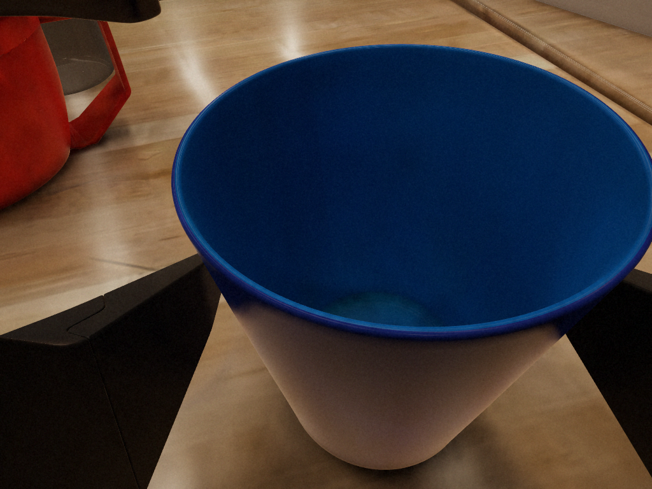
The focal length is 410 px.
depth from camera for point x=566, y=451
A rough figure will do.
Approx. 13 cm
In this picture, how far from the camera is the blue cup at x=298, y=188? A rough figure will do.
Approx. 12 cm
Is the camera closer to point x=263, y=181 than to point x=228, y=442? (Y/N)
Y
Relative to point x=3, y=400, how far back does point x=76, y=17 sit? A rough figure will do.
Approx. 12 cm
the camera and point x=99, y=300 more than 6 cm apart? (Y/N)
Y
Looking at this photo, what's the depth of point x=256, y=148? A rough figure will do.
Approx. 10 cm
Using depth, how far is the blue cup at x=298, y=188 from point x=228, y=442? A rough figure will do.
Approx. 8 cm
In three-dimensional space, how far apart are point x=256, y=148 and point x=76, y=17? A rough figure will do.
Approx. 12 cm
